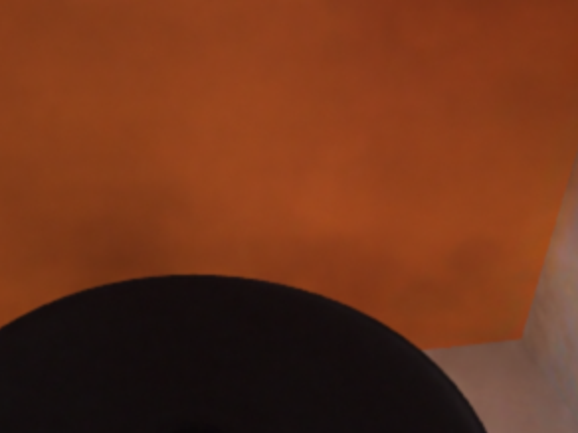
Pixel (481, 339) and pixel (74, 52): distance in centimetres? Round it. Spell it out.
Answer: nineteen centimetres
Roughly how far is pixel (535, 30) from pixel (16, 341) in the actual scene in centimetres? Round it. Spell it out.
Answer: seventeen centimetres
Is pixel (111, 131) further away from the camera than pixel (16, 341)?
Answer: yes
